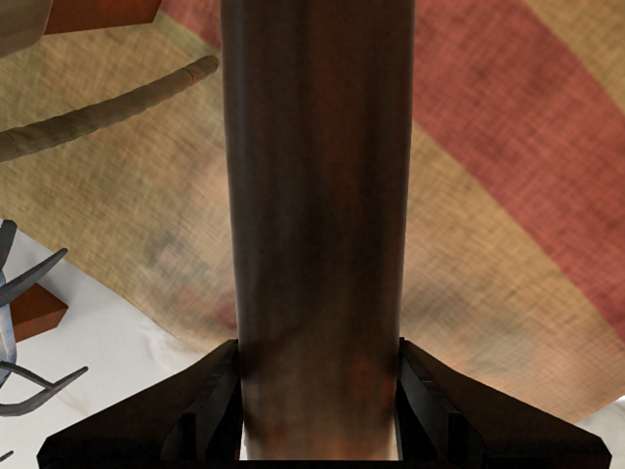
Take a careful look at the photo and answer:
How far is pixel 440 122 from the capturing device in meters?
0.285

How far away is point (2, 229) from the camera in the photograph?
203mm

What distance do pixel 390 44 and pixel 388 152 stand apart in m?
0.022

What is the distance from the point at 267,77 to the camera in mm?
109

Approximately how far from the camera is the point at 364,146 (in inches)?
4.67

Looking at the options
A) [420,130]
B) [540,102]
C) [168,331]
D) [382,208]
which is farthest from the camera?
[168,331]

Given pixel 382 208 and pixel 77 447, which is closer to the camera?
pixel 77 447

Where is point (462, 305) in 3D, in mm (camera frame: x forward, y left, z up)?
(329, -81, -38)

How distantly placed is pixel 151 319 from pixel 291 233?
32.5 cm

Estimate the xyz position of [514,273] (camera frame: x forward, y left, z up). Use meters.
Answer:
(0.312, -0.104, -0.020)

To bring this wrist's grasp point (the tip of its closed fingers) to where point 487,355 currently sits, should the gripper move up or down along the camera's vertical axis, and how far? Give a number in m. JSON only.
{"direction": "down", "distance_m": 0.030}

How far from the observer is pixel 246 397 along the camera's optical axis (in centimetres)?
16.0

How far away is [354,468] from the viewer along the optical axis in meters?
0.097

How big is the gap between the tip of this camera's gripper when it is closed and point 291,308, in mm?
47

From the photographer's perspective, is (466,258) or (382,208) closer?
(382,208)

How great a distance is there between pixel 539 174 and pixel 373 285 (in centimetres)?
17.4

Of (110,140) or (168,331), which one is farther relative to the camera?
(168,331)

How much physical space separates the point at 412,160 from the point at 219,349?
6.67 inches

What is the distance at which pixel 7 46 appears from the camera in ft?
0.642

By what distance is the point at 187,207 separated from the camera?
0.368 m

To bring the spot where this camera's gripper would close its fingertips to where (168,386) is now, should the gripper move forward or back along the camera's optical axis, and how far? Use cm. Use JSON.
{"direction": "back", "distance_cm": 5.0}

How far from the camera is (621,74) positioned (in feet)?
0.815

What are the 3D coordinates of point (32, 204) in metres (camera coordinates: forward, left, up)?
(0.416, 0.192, 0.020)

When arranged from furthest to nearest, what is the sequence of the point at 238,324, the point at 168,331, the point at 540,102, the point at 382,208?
1. the point at 168,331
2. the point at 540,102
3. the point at 238,324
4. the point at 382,208

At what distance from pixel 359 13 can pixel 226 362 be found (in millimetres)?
86

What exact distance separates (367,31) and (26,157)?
1.143ft

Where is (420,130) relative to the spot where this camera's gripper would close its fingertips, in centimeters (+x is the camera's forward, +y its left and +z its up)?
(11.1, -5.0, 8.6)
